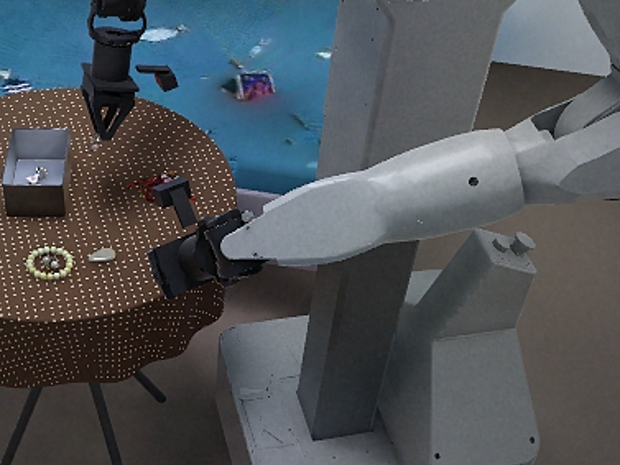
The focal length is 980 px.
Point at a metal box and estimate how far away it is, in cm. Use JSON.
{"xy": [58, 150], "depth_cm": 166.7}
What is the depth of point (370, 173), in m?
1.074
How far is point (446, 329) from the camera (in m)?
1.727
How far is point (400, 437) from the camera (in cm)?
181.1
